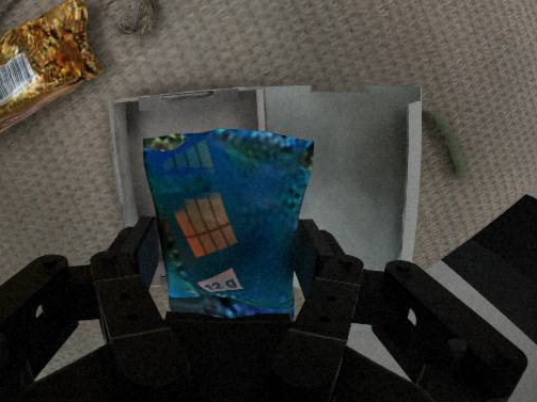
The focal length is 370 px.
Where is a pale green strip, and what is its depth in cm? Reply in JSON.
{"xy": [459, 170], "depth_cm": 25.9}
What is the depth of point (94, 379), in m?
0.061
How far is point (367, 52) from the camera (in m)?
0.251
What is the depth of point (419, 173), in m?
0.161
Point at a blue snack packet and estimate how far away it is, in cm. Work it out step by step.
Pixel: (238, 222)
Endpoints: (157, 219), (297, 226)
Span in pixels = √((297 − 157)² + (226 − 219)²) = 140 px
Physical span ≈ 5.4 cm
Distance from the camera = focal length × physical span / span in pixels = 370 × 5.4 / 140 = 14.3 cm
